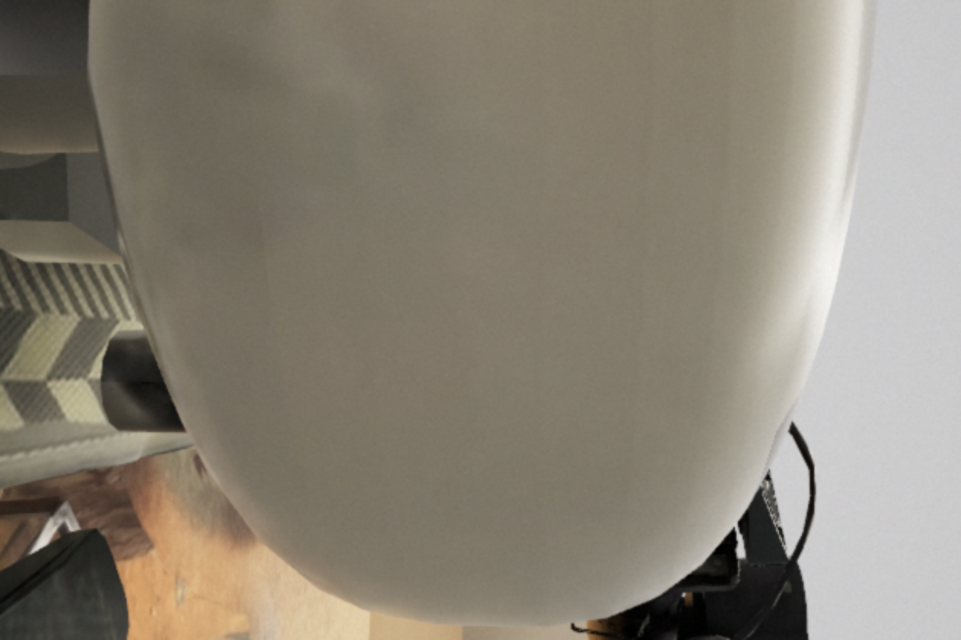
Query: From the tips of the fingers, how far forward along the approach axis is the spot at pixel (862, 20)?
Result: 0.9 inches
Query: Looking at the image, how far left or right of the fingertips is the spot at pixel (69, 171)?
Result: left 3.0 inches
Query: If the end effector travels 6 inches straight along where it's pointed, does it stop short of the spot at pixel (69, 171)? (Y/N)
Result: N
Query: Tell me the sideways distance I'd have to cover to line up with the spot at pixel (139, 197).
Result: left 1.5 inches
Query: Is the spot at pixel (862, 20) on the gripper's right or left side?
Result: right
